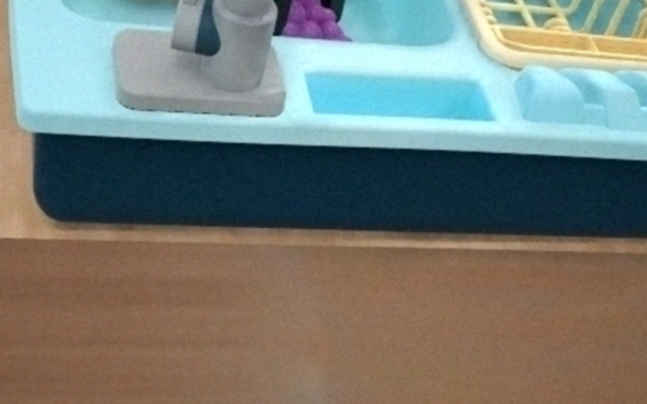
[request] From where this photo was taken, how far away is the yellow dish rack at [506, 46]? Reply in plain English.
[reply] Around 63.8cm.
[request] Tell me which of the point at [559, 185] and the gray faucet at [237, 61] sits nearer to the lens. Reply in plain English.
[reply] The gray faucet at [237, 61] is in front.
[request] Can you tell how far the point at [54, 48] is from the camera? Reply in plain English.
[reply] Estimated at 56.2cm.
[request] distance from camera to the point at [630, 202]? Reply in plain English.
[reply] It's 64.5cm away.
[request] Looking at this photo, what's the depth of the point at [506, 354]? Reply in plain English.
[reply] Estimated at 46.1cm.
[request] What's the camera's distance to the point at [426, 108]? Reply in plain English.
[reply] 62.3cm, roughly.
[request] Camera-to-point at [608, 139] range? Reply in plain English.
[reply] It's about 60.4cm away.
